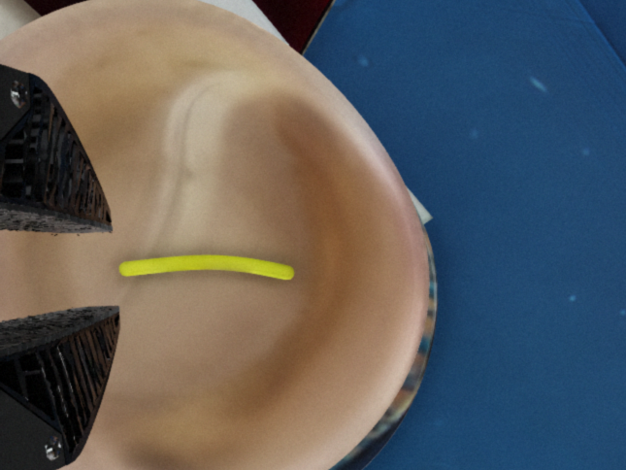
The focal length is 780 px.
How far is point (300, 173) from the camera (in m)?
0.338
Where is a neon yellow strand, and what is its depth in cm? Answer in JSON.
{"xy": [151, 266], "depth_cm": 33.0}
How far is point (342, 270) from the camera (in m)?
0.337
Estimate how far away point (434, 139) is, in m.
0.361
